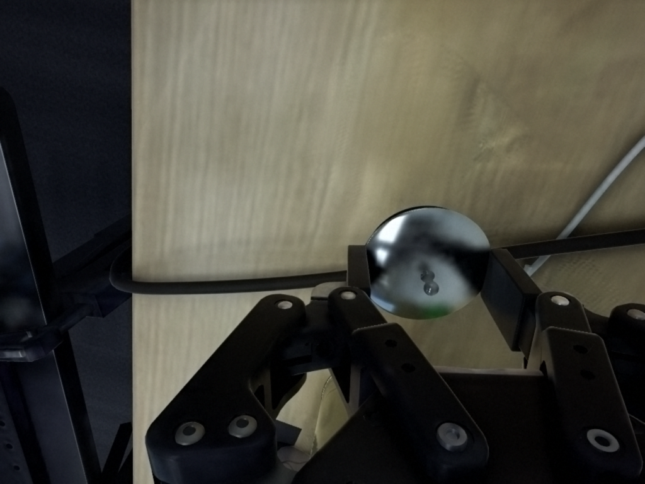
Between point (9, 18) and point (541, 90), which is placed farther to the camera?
point (9, 18)

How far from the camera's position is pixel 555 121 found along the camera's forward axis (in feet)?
0.747

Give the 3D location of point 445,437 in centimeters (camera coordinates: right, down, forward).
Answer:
(2.1, 3.4, 7.5)

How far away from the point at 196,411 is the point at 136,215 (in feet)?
0.749

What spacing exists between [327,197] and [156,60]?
0.124 meters

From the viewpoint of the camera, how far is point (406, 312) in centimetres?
17.7

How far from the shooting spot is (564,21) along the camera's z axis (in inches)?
8.27

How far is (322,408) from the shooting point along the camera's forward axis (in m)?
0.292

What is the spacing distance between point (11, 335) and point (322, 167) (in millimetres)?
246

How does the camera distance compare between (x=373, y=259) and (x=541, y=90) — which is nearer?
(x=373, y=259)

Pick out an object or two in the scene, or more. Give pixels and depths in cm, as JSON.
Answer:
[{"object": "white charging cable", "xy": [625, 162], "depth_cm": 22.6}, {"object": "black power cable", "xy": [211, 288], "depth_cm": 27.0}]

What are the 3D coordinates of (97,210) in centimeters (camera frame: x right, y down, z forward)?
(-60.1, -8.5, 116.2)

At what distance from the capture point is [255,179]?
0.265m

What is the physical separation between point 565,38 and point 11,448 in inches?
19.68

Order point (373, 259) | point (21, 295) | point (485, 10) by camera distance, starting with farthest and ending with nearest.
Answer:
point (21, 295) → point (485, 10) → point (373, 259)

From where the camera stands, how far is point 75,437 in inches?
14.80

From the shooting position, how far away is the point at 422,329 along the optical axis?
0.947 ft

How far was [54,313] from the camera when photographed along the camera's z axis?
33.8cm
